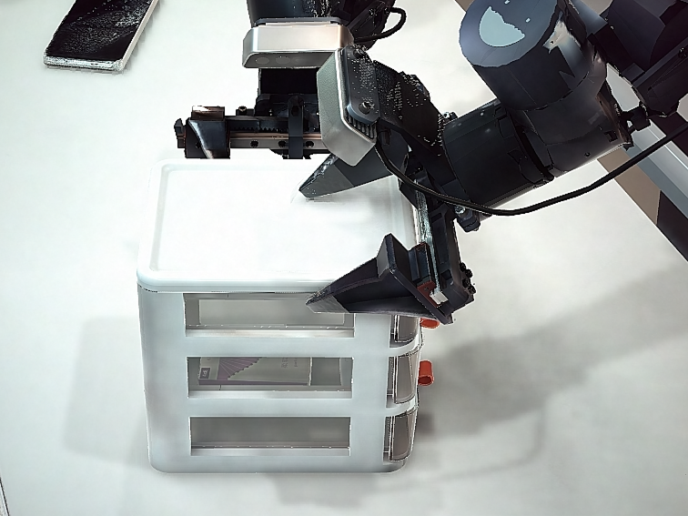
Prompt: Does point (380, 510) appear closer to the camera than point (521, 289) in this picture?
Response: yes

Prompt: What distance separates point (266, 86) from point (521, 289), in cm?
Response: 25.3

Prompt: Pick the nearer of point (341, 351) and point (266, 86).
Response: point (341, 351)

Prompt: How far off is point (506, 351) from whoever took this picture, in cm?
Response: 108.7

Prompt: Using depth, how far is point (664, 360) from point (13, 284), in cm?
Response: 49.0

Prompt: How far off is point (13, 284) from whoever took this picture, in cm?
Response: 113.6

